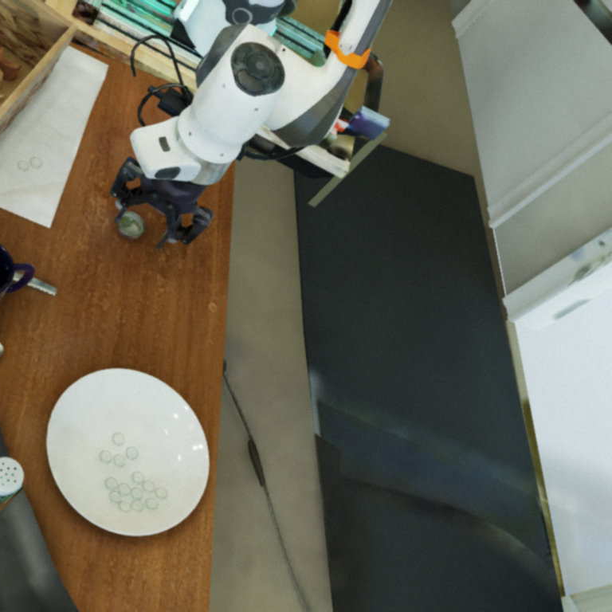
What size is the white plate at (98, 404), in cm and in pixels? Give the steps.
True span ≈ 21.9 cm
Edges: (65, 390), (189, 514)
Apparent span = √((189 - 65)² + (514 - 390)²) = 175 px
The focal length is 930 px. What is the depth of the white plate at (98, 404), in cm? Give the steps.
Distance from the camera = focal length · true span / apparent span = 930 · 21.9 / 175 = 116.4 cm
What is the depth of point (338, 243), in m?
2.69
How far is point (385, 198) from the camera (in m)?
2.87
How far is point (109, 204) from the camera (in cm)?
136.7
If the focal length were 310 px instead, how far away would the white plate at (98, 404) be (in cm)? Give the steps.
Distance from the camera = focal length · true span / apparent span = 310 · 21.9 / 175 = 38.8 cm
